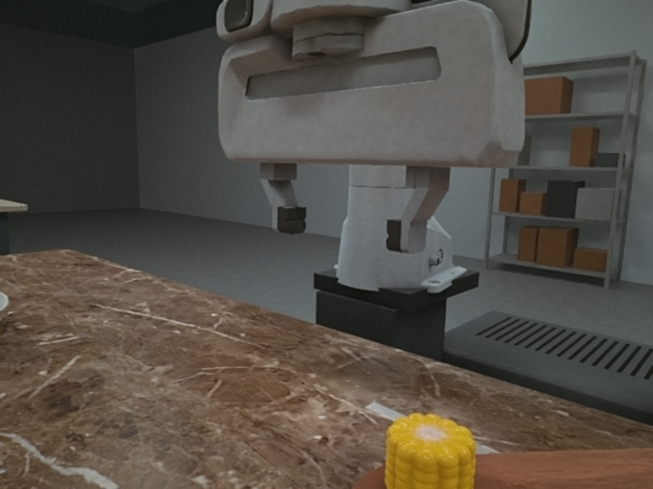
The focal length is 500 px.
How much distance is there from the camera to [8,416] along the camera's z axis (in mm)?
361

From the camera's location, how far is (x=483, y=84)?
0.215 metres

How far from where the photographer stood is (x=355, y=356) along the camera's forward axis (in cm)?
49.0

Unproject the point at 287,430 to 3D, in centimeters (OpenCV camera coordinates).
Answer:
(-2.7, 13.1, 35.0)

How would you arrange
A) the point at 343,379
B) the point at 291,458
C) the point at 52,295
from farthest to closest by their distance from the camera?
the point at 52,295 → the point at 343,379 → the point at 291,458

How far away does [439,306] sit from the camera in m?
0.737

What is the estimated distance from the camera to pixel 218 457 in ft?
1.040

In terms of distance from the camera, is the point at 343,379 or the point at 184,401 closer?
the point at 184,401

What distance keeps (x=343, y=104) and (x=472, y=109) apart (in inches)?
2.96

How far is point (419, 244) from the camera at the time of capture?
0.268 meters

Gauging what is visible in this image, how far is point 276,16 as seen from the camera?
0.866ft

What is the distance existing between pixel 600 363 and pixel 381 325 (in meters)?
0.330

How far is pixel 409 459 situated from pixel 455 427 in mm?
36

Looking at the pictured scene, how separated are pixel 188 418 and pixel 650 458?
30.2 cm

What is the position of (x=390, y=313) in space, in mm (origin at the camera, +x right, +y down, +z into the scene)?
(84, 91, 652)

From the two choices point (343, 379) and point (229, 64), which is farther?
point (343, 379)

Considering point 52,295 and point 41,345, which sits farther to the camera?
point 52,295

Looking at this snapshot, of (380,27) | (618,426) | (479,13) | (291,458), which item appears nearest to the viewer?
(479,13)

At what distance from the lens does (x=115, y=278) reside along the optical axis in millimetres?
788

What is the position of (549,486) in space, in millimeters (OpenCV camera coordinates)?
(120, 131, 267)

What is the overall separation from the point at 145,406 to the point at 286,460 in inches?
5.17

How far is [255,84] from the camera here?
319 mm

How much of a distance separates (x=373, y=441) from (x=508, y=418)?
111 mm
